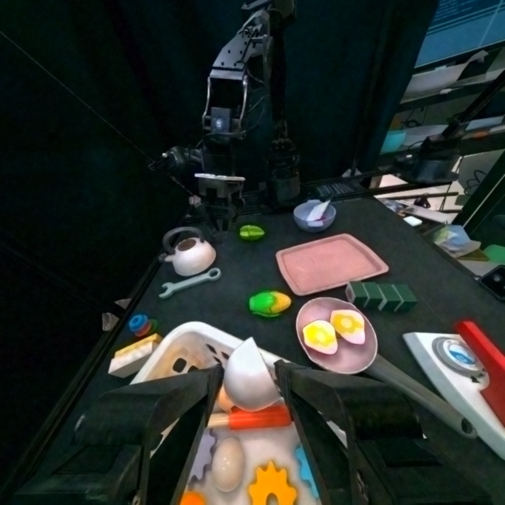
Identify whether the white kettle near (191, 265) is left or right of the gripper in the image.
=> left
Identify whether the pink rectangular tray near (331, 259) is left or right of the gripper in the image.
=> right
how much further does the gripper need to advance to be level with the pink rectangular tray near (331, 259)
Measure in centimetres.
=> 27.0
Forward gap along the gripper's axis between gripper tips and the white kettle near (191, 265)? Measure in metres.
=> 0.291
